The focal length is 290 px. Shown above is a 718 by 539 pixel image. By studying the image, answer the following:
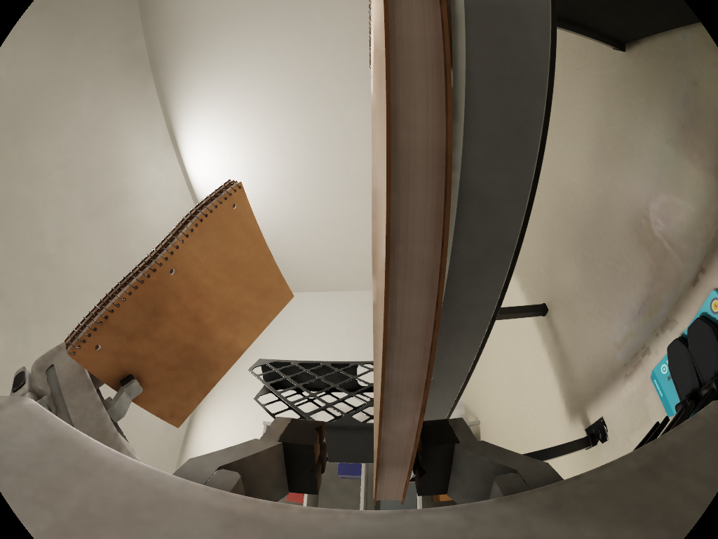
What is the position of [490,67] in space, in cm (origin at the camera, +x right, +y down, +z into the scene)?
(2.7, -4.2, 4.6)

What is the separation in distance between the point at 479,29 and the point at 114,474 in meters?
0.104

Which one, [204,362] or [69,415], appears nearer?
[69,415]

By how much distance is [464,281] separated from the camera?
8.7 cm

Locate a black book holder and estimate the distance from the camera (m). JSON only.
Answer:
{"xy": [348, 446], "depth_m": 0.359}

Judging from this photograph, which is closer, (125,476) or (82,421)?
(125,476)

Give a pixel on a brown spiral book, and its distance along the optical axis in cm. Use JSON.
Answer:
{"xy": [418, 303], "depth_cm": 4.2}

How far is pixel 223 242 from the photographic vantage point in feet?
1.016

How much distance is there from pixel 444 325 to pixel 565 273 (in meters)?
1.200

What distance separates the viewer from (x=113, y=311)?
0.195 metres

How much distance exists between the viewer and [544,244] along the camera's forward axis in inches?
45.32

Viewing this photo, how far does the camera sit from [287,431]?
0.068m

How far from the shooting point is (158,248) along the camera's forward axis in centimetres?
24.2

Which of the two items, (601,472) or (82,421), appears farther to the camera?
(82,421)

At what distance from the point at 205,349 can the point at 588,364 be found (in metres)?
1.162

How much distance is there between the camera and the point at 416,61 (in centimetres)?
3.0

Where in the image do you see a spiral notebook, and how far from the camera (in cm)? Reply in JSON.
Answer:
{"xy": [153, 254], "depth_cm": 23.3}

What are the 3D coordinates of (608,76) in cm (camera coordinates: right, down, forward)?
(78.3, -60.4, 52.5)

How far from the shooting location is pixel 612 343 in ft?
2.208

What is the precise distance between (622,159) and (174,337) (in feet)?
3.677
